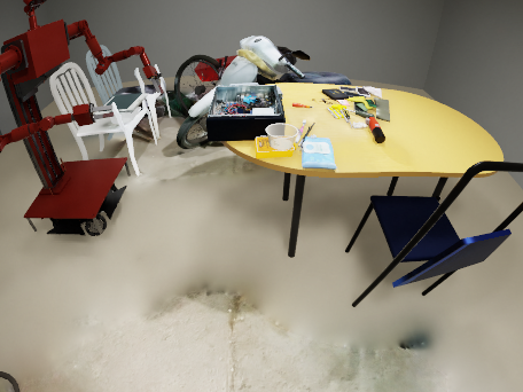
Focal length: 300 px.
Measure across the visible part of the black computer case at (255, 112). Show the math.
Actual size: about 28.4 cm
Opposite edges: (207, 114), (284, 111)
Size in pixels = sqrt((284 - 207)^2 + (114 - 111)^2) = 77 px
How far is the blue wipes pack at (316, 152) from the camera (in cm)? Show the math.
Actual size: about 11.1 cm
Opposite edges: (301, 152), (333, 152)
Size in pixels = 333 - 301 = 32 px
Distance from the camera = focal length * actual size / size in pixels = 300 * 11.1 / 32 = 104.1 cm
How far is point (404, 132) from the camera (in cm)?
123.6
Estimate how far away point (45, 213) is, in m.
1.323
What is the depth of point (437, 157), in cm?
110.2
